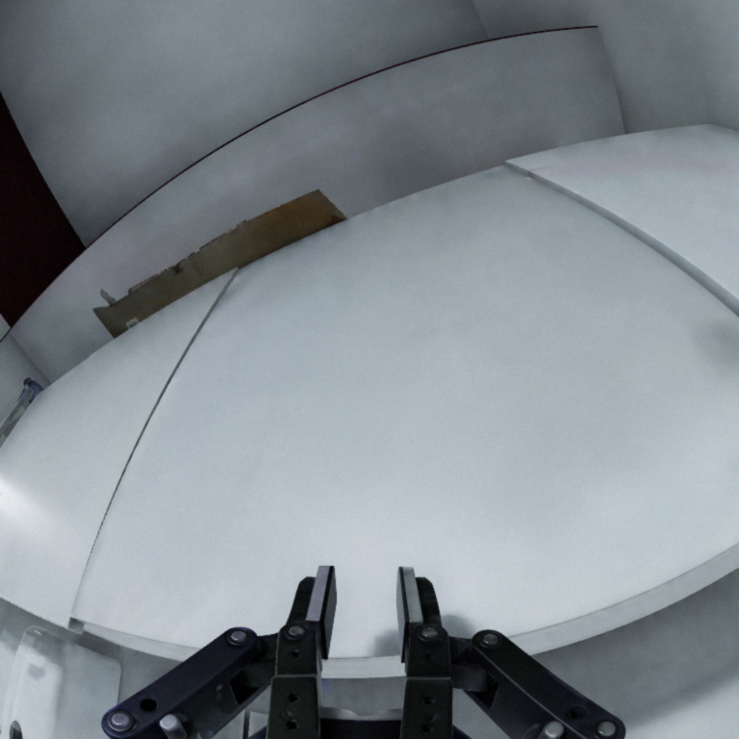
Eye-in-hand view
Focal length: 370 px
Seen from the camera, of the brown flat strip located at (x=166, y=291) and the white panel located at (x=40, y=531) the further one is the brown flat strip.
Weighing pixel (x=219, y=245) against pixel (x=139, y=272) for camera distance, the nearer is pixel (x=219, y=245).
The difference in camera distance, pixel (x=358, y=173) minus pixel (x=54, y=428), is 44.9 cm.
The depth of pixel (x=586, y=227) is 34.5 cm.
